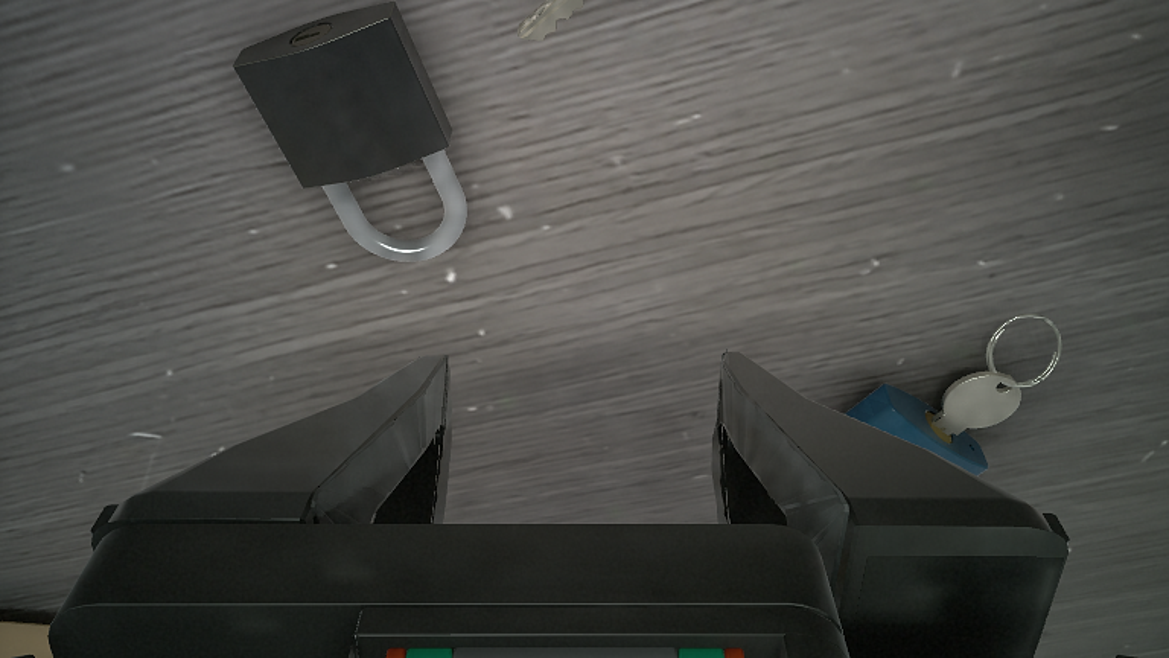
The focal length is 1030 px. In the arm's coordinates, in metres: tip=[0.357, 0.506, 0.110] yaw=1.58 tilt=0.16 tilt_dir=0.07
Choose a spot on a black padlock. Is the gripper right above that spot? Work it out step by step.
Black padlock: at (332, 69)
Where the gripper would land: (577, 214)
Offset right in the image ≈ -0.044 m
Offset up in the image ≈ 0.040 m
Image right, in the arm's axes = (cos(yaw), sin(yaw)) = (cos(1.58), sin(1.58)) = (-0.009, 1.000)
Image up, in the arm's axes = (-sin(yaw), cos(yaw)) = (-1.000, -0.009)
Move = offset right × image right + offset up × image up = -0.044 × (-0.009, 1.000) + 0.040 × (-1.000, -0.009) = (-0.040, -0.044) m
New position = tip + move = (0.357, 0.506) + (-0.040, -0.044) = (0.317, 0.462) m
Distance to move = √((-0.040)² + (-0.044)²) = 0.059 m
Lined up (within 0.02 m)? 0.059 ≥ 0.02, so no
